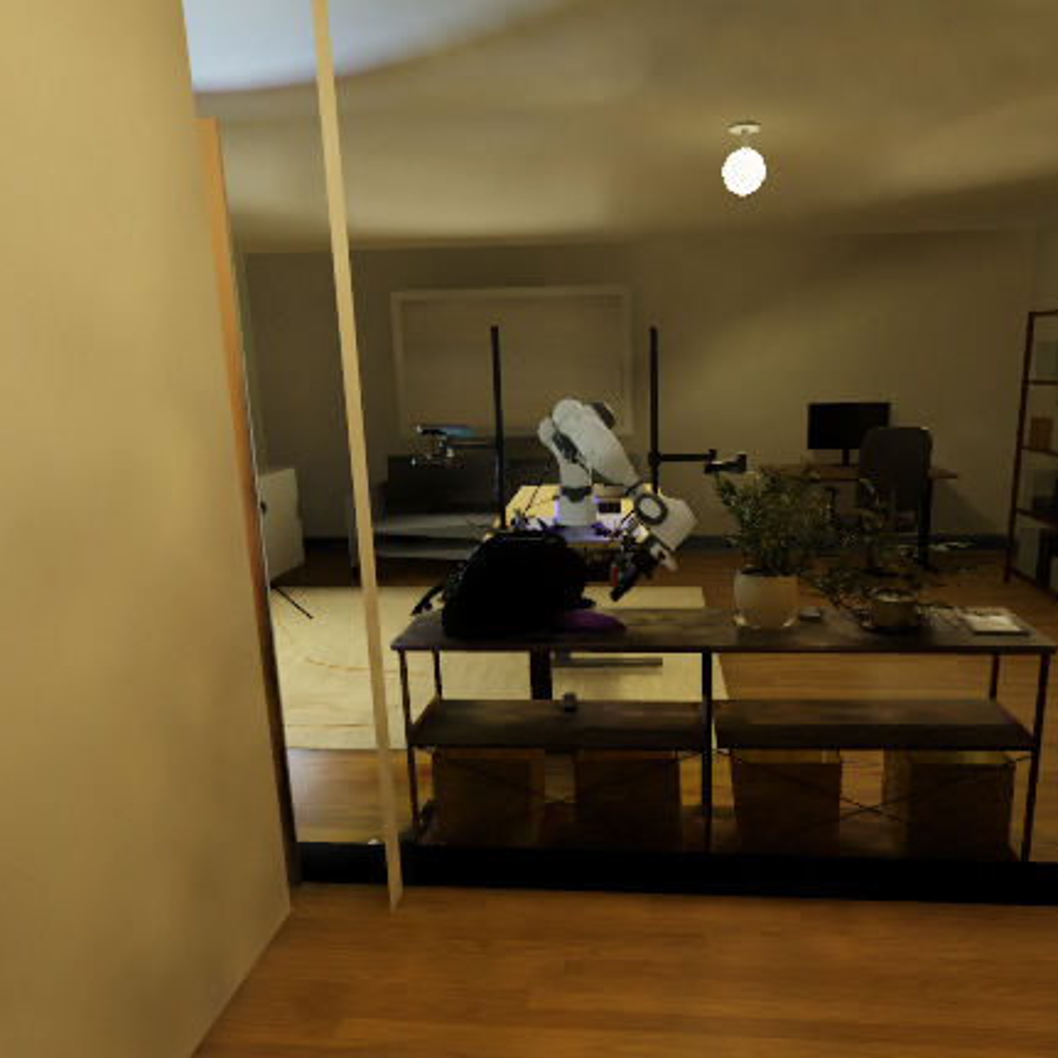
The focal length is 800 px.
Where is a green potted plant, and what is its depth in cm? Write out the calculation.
Pixel: (774, 580)
Opposite edges: (778, 464), (797, 600)
Size in pixels = sqrt((797 - 778)^2 + (600 - 464)^2) = 137 px
True size ≈ 38.8 cm
Distance from the camera = focal length * true size / size in pixels = 800 * 38.8 / 137 = 226.6 cm
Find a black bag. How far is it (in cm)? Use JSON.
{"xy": [538, 570], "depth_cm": 217.7}
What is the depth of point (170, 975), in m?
1.746
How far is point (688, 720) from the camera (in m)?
2.423
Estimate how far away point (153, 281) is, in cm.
169.3
